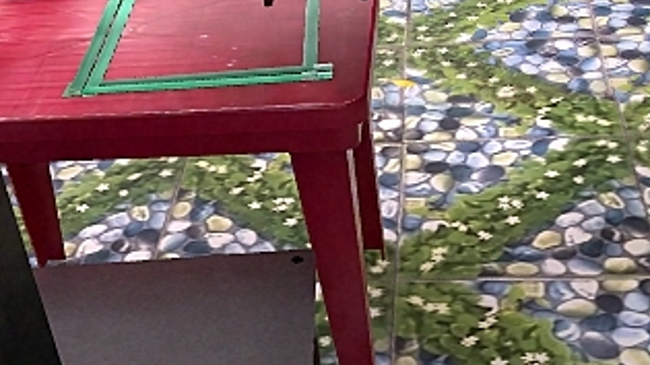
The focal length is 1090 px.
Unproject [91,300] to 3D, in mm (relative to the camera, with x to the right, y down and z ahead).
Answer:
(-242, 122, 1130)

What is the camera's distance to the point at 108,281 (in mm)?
1154

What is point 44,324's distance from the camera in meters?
0.92

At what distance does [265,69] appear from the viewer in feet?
3.76

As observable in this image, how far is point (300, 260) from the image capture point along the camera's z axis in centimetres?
115.3

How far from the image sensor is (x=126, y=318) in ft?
3.61

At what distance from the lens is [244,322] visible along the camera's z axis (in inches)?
42.40

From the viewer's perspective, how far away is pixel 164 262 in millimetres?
1172

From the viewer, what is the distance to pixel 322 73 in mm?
1128

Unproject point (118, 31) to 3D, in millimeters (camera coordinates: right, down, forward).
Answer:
(-238, -173, 1259)

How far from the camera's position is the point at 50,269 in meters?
1.18

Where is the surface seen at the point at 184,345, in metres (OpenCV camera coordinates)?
(-0.136, 0.158, 1.057)
